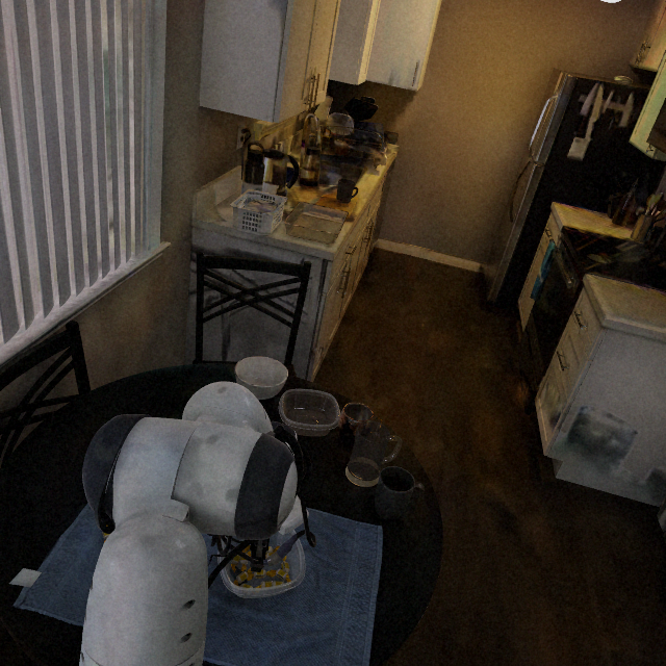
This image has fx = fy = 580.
How far back from the lens is the chair at x=282, y=269?
The camera is 7.7 feet from the chair at x=282, y=269.
Not the pixel distance, the real one: how far is the empty clear plastic container at x=324, y=406 from the chair at x=282, y=269?
approx 2.6 feet
what is distance of the gray mug at x=390, y=497 to the camera
Depth: 4.5 feet.
Is the clear glass at x=378, y=434 further back in the scene than pixel x=633, y=665? Reply YES or NO.
NO
the camera and the white basket at x=262, y=212 less than 20 feet apart? Reply YES or NO.
YES
